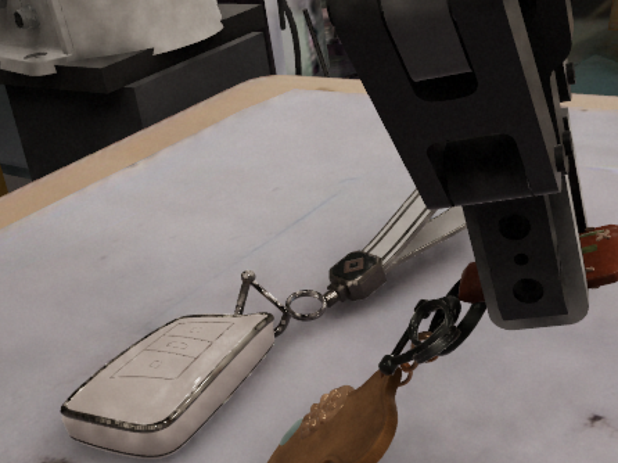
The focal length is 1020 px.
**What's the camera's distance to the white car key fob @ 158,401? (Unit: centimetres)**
29.6

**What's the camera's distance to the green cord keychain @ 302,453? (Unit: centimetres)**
26.2

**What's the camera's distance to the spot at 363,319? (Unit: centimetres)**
35.3

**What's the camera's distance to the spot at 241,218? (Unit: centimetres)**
45.2

